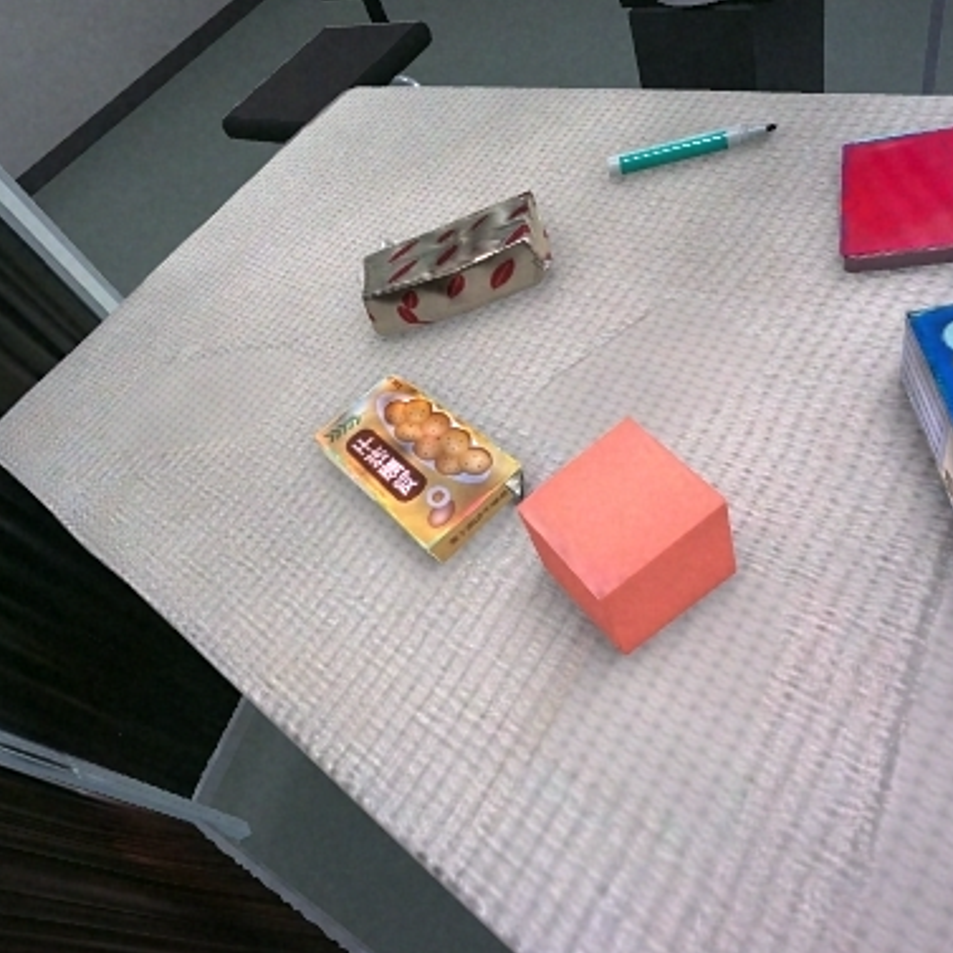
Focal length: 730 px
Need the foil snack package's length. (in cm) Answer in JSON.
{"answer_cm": 15}
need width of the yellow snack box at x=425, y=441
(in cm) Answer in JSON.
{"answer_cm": 8}
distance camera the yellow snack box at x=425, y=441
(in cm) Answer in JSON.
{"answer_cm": 48}
